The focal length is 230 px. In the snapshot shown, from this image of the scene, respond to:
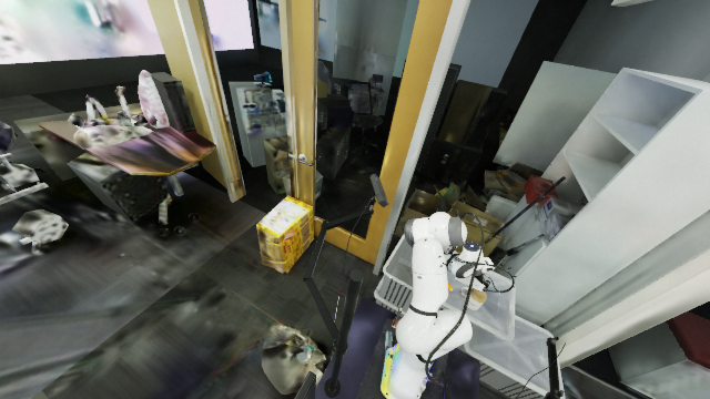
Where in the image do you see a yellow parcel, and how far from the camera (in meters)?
(277,235), 1.843 meters

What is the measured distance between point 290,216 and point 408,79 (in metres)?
1.376

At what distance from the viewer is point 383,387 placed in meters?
0.895

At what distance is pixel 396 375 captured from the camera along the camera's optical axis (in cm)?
87.0

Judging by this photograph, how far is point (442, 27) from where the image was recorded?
109.2 cm

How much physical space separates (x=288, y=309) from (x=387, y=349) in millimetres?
1114

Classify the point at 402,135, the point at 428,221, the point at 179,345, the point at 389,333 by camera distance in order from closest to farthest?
the point at 428,221
the point at 389,333
the point at 402,135
the point at 179,345

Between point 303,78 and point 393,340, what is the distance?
1628mm

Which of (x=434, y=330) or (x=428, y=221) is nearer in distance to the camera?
(x=434, y=330)

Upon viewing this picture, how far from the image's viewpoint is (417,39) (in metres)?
1.160

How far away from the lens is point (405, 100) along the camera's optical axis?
1338mm

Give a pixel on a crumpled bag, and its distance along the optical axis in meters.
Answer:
[280, 366], 1.512 meters

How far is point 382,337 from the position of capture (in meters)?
1.074

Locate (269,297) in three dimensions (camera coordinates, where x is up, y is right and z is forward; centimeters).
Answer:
(-80.8, -70.7, 191.1)

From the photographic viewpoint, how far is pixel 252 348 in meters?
1.622

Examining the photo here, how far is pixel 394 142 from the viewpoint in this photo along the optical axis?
4.939 feet

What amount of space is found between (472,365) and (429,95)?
129.0 centimetres

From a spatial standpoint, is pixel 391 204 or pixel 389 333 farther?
pixel 391 204

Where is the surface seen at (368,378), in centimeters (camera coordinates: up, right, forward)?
(-73.1, 5.7, 94.8)
